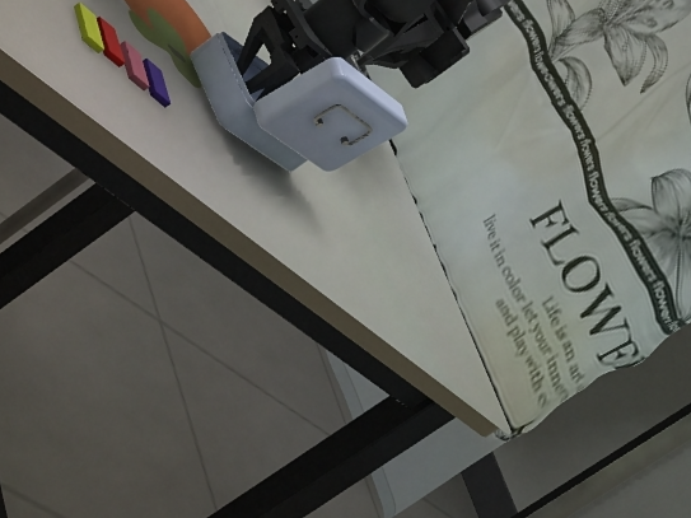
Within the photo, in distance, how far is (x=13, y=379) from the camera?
300.5 cm

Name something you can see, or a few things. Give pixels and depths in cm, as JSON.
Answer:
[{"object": "box", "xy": [345, 106], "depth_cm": 186.9}, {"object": "yellow domino", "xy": [83, 21], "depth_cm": 173.2}, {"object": "pink domino", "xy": [131, 68], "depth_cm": 176.6}]

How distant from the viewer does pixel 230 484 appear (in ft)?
11.269

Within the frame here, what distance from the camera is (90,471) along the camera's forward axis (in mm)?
3042

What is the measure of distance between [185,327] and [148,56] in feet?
6.059

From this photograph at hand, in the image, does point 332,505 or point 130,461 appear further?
point 332,505

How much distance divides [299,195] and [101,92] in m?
0.331

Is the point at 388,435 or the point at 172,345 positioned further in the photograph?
the point at 172,345

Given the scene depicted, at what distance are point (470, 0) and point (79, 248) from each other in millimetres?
677

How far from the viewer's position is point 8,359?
3029 millimetres

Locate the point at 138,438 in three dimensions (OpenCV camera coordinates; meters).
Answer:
(-0.312, 0.270, 3.240)

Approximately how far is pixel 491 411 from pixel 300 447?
172.3 centimetres

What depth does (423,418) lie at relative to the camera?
2088 millimetres

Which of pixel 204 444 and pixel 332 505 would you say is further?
pixel 332 505

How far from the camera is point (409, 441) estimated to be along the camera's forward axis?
210.9 cm

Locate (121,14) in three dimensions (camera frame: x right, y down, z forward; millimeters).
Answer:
(-192, -210, 1845)

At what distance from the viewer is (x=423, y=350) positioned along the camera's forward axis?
6.618 feet

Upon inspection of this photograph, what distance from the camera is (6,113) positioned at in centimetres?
166.1
